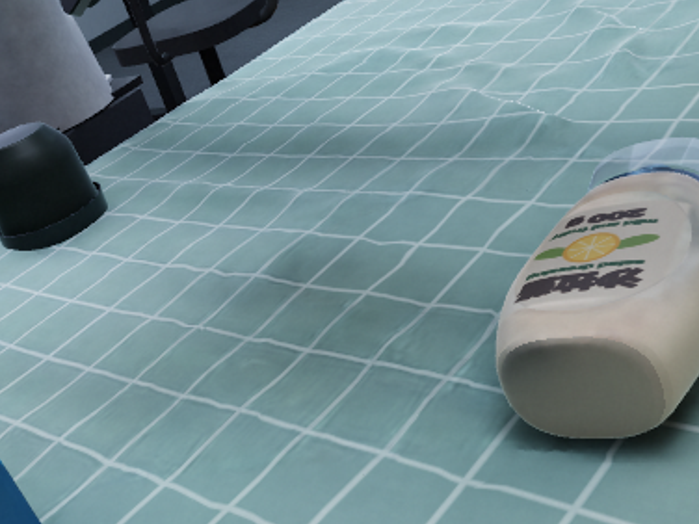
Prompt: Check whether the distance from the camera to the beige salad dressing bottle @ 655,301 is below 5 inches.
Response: no

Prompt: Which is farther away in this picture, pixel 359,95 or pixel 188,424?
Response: Pixel 359,95.

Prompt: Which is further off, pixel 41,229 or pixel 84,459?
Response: pixel 41,229

